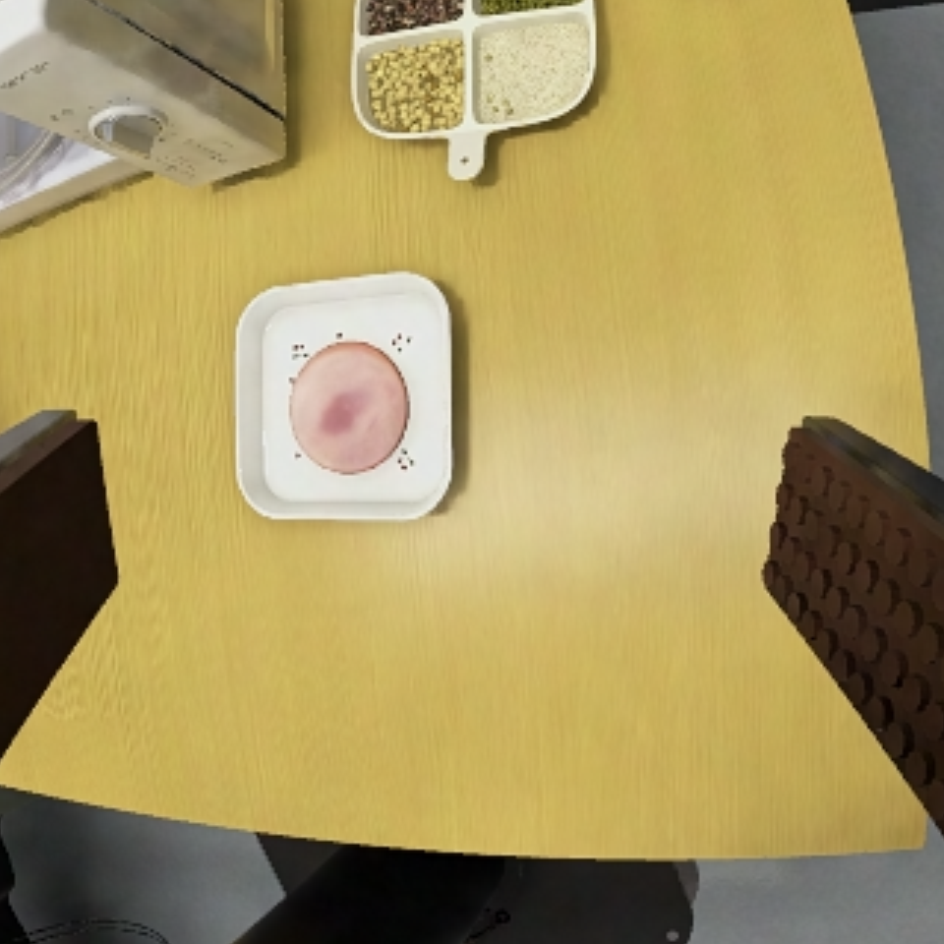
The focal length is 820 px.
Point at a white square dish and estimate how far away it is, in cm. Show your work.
Pixel: (278, 470)
Endpoints: (343, 277), (343, 518)
Span in the image = 518 - 277 = 241 px
Physical span ≈ 15.2 cm
Depth = focal length × physical span / span in the image = 820 × 15.2 / 241 = 51.7 cm
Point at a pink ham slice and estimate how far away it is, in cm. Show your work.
Pixel: (346, 420)
Endpoints: (349, 342), (349, 474)
Span in the image = 474 - 342 = 132 px
Physical span ≈ 8.5 cm
Depth = focal length × physical span / span in the image = 820 × 8.5 / 132 = 52.8 cm
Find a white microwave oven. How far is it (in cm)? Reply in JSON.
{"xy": [160, 19], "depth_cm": 37.7}
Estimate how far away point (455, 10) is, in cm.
47.1
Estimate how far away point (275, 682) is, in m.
0.557
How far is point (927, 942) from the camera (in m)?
1.032
